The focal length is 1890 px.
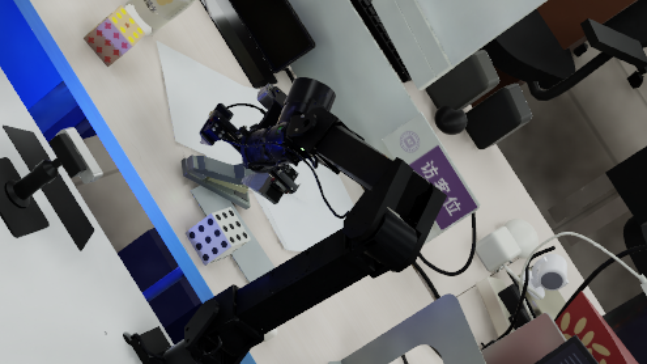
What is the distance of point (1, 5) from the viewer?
2.90 meters

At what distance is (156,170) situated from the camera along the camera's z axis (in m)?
2.76

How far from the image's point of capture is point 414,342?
2.79 meters

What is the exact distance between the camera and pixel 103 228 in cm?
393.0

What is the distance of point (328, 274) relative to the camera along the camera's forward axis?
2.35m

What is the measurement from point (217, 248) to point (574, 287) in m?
1.15

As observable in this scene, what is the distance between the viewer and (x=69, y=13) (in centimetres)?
280.8

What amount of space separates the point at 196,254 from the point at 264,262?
0.502ft

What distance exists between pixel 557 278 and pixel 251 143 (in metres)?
0.86

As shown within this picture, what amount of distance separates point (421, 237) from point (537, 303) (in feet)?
3.37

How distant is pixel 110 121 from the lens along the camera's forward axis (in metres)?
2.73

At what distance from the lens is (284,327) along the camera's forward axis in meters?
2.79

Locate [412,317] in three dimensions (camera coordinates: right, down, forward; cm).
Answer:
(13.1, 19.9, 279.3)

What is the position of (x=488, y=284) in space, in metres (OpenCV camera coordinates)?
(0.286, 0.179, 3.316)
